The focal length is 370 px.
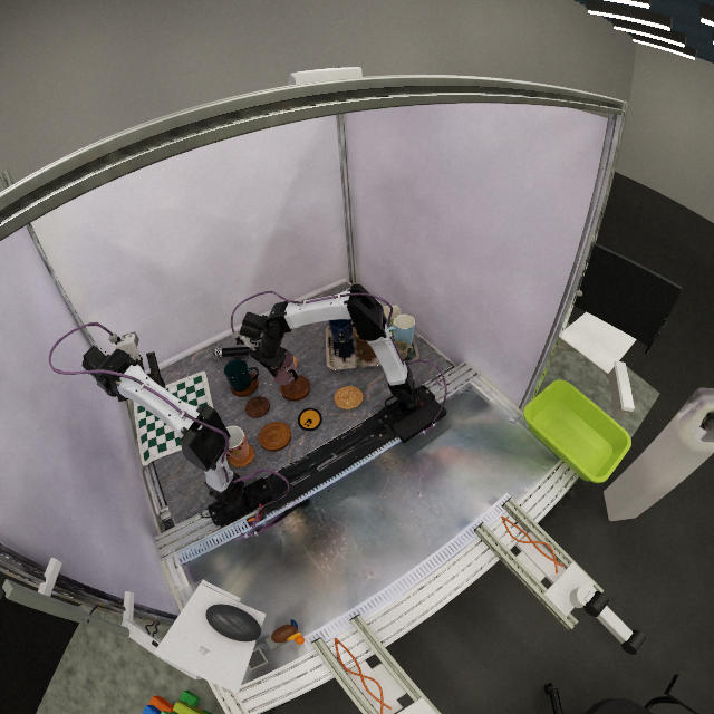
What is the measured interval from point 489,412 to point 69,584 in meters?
1.232

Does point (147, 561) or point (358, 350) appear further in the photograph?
point (358, 350)

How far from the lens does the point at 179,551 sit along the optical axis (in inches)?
35.05

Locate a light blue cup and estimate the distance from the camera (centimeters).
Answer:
[404, 334], 135.0 centimeters

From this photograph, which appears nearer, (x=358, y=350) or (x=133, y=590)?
(x=133, y=590)

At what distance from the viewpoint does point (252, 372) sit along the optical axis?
1381mm

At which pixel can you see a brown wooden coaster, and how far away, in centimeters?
(269,437), 116.3 centimeters

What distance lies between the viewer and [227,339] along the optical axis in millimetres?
1522

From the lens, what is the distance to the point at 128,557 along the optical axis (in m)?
0.700

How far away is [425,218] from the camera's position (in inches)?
46.27

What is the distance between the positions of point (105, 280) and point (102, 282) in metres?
0.016

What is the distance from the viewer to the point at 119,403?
1.261m

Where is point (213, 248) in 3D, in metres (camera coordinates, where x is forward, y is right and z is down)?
(1.312, -0.552, -0.419)

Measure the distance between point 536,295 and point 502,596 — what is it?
1.343m

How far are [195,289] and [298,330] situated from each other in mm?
460

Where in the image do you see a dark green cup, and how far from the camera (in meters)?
(240, 380), 1.256 meters

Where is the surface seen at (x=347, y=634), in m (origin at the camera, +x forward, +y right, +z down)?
(0.738, -0.023, 0.686)

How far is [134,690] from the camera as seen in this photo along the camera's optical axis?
0.599 meters

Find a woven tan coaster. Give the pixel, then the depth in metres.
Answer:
(348, 401), 1.252 metres

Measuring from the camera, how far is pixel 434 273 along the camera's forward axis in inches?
50.40

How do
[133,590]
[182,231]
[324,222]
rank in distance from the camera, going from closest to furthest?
1. [133,590]
2. [182,231]
3. [324,222]
